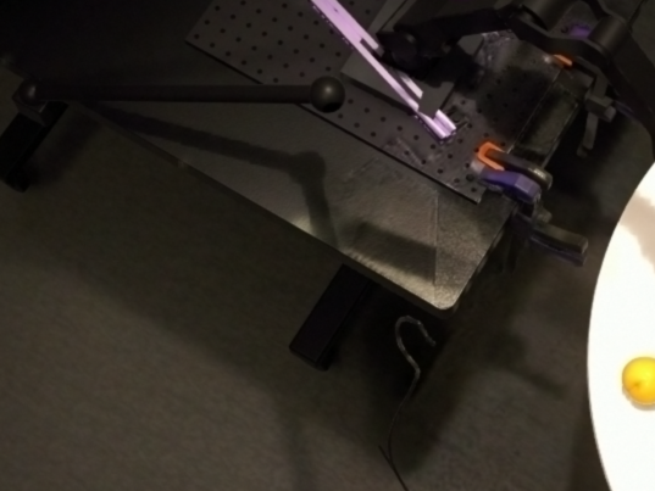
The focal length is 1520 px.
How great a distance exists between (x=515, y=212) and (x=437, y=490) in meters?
0.83

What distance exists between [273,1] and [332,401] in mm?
912

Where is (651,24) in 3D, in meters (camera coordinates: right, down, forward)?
(0.637, -0.434, 2.974)

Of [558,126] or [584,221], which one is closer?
[558,126]

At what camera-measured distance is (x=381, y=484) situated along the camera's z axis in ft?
8.80

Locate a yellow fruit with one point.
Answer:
[643,385]

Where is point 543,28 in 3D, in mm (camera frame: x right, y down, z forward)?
(235, -236, 1649)

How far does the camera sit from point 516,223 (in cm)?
202.6

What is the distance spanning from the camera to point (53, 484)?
2.72 meters

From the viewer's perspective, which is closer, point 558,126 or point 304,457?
point 558,126

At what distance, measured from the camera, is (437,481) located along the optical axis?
267.8 cm

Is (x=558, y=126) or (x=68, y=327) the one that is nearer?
(x=558, y=126)

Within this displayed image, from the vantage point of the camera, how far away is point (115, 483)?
2.71 meters

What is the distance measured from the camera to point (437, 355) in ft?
9.06

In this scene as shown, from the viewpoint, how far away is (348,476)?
8.828ft

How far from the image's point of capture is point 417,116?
198.4 centimetres

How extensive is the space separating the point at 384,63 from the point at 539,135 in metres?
0.23

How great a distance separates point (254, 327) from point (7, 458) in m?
0.50
